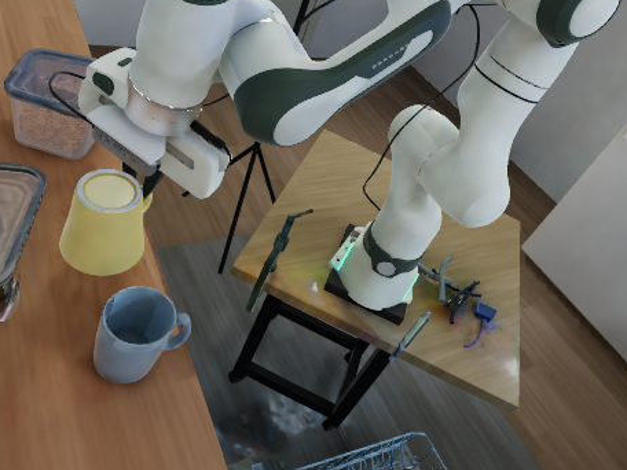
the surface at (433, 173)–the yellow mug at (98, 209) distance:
0.51 m
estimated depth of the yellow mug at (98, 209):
0.63 m
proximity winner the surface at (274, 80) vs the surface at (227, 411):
The surface at (274, 80)
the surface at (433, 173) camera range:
0.85 m
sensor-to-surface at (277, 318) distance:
1.98 m
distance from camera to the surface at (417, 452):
1.81 m
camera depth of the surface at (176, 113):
0.56 m
